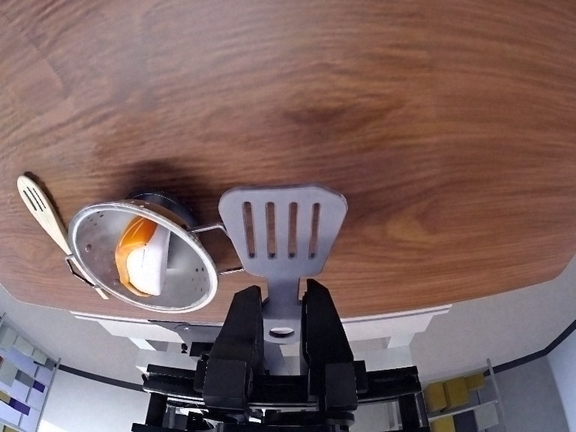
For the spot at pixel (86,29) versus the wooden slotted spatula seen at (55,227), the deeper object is the wooden slotted spatula seen at (55,227).
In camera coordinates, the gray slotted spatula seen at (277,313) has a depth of 12.5 cm.
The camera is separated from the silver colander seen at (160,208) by 14.2 cm.
